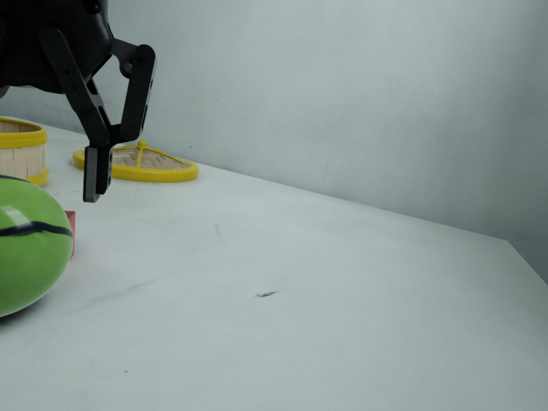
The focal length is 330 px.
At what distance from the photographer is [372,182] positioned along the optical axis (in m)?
0.623

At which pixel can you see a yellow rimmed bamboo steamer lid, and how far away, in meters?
(169, 171), 0.524 meters

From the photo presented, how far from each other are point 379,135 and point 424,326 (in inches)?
17.02

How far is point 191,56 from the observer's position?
2.430 feet

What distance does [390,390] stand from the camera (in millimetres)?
171

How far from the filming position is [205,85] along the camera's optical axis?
0.737 m

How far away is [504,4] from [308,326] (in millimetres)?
579

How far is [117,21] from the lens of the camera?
32.02 inches

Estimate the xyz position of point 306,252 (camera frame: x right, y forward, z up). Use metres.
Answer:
(0.033, 0.337, -0.049)

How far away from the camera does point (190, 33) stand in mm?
732

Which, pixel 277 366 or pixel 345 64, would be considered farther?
pixel 345 64

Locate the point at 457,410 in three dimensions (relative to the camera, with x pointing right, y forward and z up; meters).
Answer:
(0.091, 0.167, -0.102)

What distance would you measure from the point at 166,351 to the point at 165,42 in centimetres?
78.2

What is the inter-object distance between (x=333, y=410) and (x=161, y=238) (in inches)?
8.36

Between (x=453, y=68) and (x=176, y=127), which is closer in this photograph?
(x=453, y=68)

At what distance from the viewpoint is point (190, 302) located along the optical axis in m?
0.212

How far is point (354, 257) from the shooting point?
349 mm

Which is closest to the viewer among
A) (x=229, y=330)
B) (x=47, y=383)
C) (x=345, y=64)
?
(x=47, y=383)
